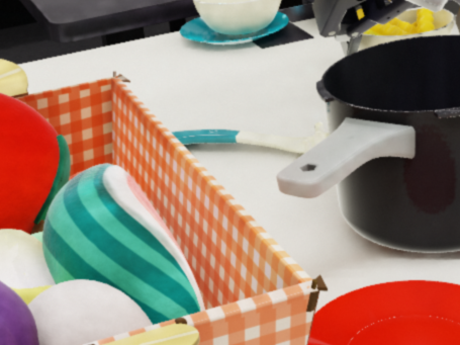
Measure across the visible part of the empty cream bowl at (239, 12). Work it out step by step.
Actual size ≈ 7.3 cm
Edge pixels: (196, 7), (278, 7)
Size in the image = 278 − 196 = 82 px
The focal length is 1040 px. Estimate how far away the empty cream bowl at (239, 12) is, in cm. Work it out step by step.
Distance from the camera = focal length × actual size ÷ size in the image = 1040 × 7.3 ÷ 82 = 92.6 cm
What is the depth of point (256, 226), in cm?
37.2
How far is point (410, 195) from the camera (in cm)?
51.5
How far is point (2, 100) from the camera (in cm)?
49.1
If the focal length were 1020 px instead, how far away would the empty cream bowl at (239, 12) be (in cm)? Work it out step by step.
Distance from the camera = focal length × actual size ÷ size in the image = 1020 × 7.3 ÷ 82 = 90.8 cm
